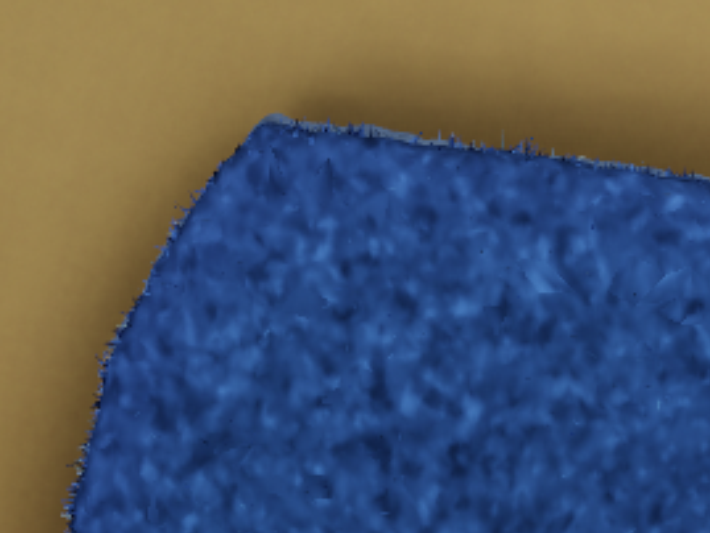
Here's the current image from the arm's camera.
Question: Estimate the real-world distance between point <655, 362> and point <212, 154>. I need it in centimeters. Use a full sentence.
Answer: In the real scene, point <655, 362> and point <212, 154> are separated by 3.8 centimeters, point to point.

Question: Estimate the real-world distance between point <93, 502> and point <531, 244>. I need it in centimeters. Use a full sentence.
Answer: In the real scene, point <93, 502> and point <531, 244> are separated by 3.3 centimeters, point to point.

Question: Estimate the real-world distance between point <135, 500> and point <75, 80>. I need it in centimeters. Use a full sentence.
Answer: In the real scene, point <135, 500> and point <75, 80> are separated by 3.3 centimeters, point to point.

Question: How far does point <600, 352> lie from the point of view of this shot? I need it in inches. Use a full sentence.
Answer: From where the picture was taken, point <600, 352> is about 4.8 inches away.

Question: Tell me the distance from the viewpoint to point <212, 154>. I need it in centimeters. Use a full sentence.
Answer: Point <212, 154> lies at roughly 14.1 centimeters from the camera.

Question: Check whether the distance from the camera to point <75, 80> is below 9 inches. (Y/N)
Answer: Y

